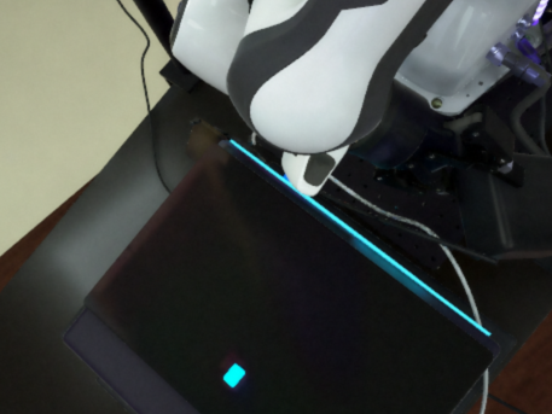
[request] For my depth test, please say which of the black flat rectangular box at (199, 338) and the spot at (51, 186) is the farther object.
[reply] the spot at (51, 186)
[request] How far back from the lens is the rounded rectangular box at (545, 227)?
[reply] 59.1 centimeters
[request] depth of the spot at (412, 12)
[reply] 30.7 centimeters
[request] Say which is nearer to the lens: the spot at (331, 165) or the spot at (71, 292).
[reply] the spot at (331, 165)
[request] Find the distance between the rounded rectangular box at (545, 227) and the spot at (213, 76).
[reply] 35.4 centimeters
